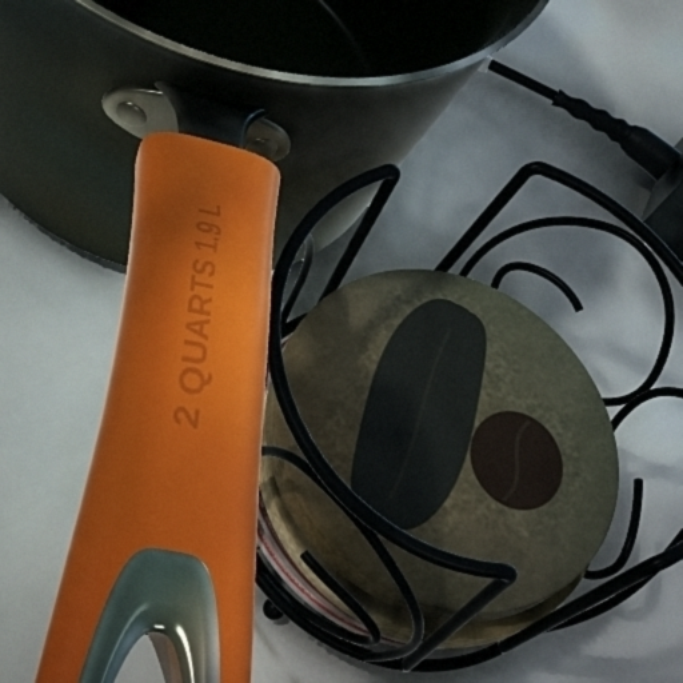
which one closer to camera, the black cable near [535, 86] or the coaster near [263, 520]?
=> The coaster.
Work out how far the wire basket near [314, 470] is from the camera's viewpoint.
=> The wire basket near [314, 470] sits about 24.9 centimetres away.
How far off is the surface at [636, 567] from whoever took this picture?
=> Close to 26.6 centimetres.
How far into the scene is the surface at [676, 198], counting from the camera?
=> It's about 40.9 centimetres away.
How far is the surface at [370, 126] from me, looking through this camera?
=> The camera is 29.4 centimetres from the surface at [370, 126].
